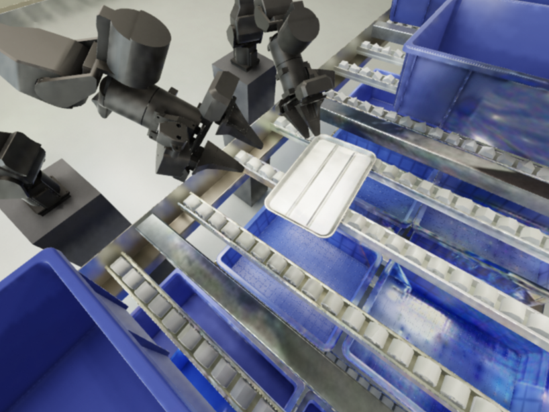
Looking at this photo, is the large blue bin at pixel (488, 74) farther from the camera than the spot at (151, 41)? Yes.
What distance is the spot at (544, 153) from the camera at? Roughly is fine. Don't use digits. Fifty-three centimetres.
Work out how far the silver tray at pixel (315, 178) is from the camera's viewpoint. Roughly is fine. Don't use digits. Fifty-seven centimetres.
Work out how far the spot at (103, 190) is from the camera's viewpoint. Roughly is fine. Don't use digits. One hundred forty-three centimetres.
